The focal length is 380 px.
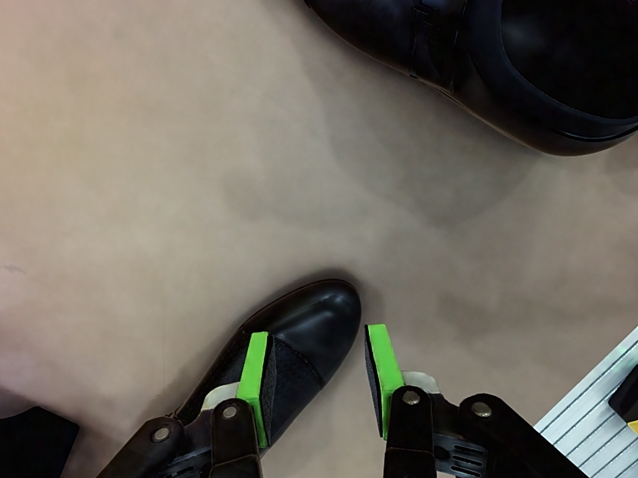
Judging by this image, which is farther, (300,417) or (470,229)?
(300,417)

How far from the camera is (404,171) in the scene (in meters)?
0.275

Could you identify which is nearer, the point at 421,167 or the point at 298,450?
the point at 421,167

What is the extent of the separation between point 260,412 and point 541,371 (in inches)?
11.96

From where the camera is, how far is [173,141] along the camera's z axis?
10.47 inches

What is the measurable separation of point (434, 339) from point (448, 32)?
232mm

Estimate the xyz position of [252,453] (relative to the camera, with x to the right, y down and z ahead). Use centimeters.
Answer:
(-1.7, 5.6, 9.7)

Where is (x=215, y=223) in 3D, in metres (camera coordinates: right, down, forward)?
(-0.078, -0.011, 0.285)

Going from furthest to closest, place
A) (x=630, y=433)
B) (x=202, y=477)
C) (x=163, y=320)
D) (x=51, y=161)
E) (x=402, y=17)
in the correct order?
1. (x=630, y=433)
2. (x=163, y=320)
3. (x=51, y=161)
4. (x=402, y=17)
5. (x=202, y=477)

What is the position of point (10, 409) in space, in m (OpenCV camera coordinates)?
(-0.277, 0.153, 0.335)

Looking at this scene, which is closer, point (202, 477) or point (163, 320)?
point (202, 477)

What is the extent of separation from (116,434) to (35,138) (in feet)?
0.868

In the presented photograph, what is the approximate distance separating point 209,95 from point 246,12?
57 mm

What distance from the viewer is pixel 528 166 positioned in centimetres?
27.5

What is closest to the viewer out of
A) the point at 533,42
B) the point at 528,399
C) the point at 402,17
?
the point at 402,17

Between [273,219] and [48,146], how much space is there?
0.166 m

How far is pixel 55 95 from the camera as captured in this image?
0.255 metres

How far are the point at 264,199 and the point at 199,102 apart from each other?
7.9 centimetres

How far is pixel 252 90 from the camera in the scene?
10.09 inches

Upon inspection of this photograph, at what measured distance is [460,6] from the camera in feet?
0.552

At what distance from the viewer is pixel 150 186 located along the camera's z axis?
275mm

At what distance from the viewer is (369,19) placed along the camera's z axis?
0.206m

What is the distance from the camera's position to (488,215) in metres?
0.286
